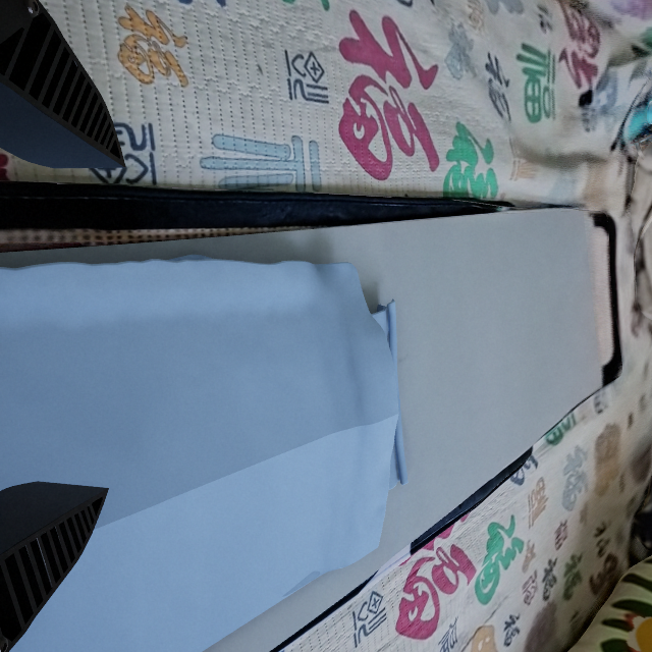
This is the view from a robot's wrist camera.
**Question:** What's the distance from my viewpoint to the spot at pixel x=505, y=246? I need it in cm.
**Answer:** 86.3 centimetres

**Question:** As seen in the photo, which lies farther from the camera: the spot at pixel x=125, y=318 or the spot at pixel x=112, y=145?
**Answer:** The spot at pixel x=125, y=318

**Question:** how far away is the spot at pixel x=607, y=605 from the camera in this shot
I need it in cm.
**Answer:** 121.5 centimetres

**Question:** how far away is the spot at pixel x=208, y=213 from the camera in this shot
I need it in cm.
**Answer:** 47.8 centimetres

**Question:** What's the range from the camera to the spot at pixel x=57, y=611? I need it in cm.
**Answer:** 33.6 centimetres

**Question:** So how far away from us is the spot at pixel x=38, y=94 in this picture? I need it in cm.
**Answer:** 12.0 centimetres

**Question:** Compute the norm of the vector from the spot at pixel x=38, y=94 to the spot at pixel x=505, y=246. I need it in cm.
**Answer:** 82.5 centimetres

